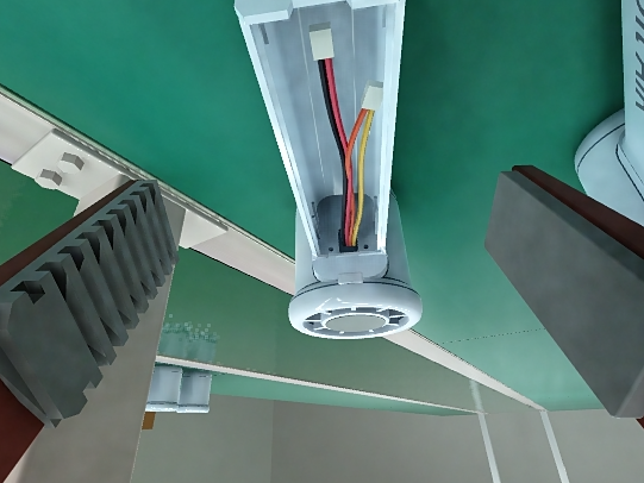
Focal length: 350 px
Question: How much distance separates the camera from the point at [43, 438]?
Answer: 10.4 centimeters

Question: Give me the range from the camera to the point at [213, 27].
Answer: 10.0 centimeters

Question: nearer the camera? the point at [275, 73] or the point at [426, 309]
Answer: the point at [275, 73]

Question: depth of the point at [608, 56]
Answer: 11.3 centimeters

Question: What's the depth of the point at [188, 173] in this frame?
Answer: 15.7 centimeters

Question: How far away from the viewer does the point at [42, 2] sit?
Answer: 9.2 centimeters

